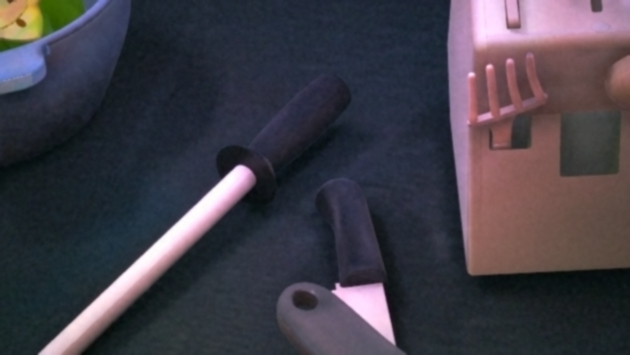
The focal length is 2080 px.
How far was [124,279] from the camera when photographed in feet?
2.141

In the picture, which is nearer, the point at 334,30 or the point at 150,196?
the point at 150,196

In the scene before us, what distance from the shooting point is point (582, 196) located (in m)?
0.638

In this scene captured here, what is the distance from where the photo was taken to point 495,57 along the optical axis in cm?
58.7

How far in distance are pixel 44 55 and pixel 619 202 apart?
0.198 meters

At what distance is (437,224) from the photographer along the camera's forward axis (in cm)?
68.9

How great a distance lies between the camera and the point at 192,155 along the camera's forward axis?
731 millimetres

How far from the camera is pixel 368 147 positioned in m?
0.728

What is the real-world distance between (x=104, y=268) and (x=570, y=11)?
18.6 centimetres

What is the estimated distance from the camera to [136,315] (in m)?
0.659

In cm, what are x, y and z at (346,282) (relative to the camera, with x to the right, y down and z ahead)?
(1.0, 3.3, 65.0)

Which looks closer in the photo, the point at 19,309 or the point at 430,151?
the point at 19,309

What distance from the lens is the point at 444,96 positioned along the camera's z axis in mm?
752

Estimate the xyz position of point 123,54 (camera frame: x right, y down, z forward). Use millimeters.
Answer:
(-73, -46, 789)

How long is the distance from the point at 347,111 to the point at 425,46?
0.168ft

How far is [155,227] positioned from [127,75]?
9.8 centimetres

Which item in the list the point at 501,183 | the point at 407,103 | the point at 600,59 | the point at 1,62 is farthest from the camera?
the point at 407,103
